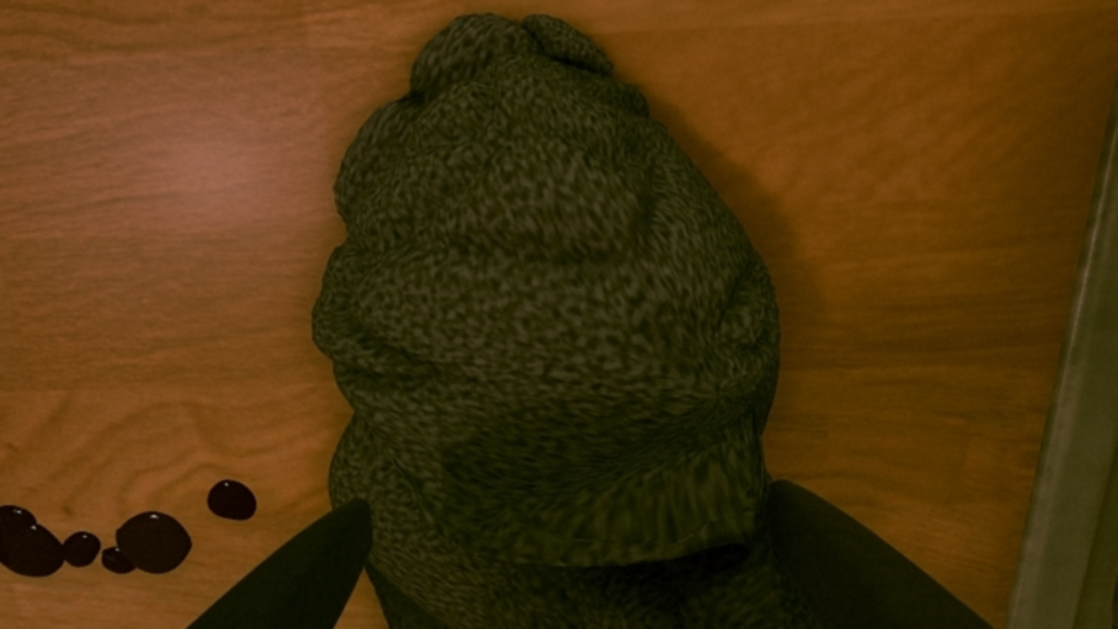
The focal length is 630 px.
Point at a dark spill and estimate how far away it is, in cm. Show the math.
Location: (232, 495)
Endpoints: (209, 492), (256, 508)
Size in the image = √((256 − 209)² + (508 − 492)²) = 50 px
Actual size ≈ 1.7 cm
Distance = focal length × actual size ÷ size in the image = 630 × 1.7 ÷ 50 = 21.4 cm
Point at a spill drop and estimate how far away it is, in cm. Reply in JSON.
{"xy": [32, 556], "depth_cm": 22.6}
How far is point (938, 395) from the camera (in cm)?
20.8
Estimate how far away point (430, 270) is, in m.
0.157
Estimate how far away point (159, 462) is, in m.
0.218
